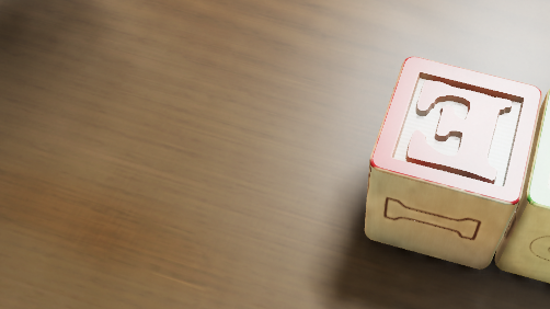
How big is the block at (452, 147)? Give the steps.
Physical size ≈ 4.1 cm
Opposite edges: (426, 255), (472, 70)
Apparent size = √((472 − 426)² + (255 − 70)²) = 191 px
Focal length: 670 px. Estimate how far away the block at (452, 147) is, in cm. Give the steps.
Distance = focal length × physical size / apparent size = 670 × 4.1 / 191 = 14.4 cm
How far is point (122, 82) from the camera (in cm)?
17.4
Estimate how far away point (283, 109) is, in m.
0.172
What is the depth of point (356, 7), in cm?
19.0
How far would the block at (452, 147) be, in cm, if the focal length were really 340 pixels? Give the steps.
Distance = focal length × physical size / apparent size = 340 × 4.1 / 191 = 7.3 cm
